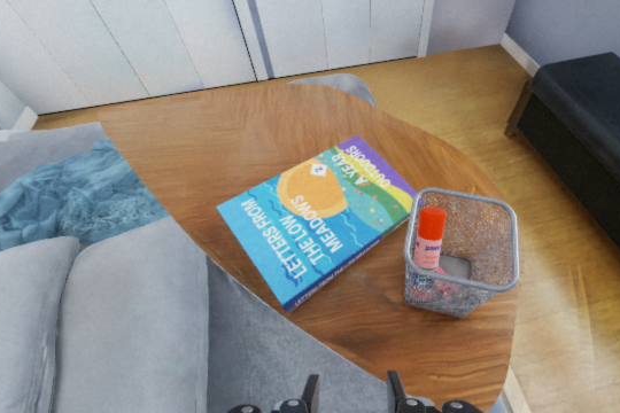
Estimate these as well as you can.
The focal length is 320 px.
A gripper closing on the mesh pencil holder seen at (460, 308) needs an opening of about 10 cm.
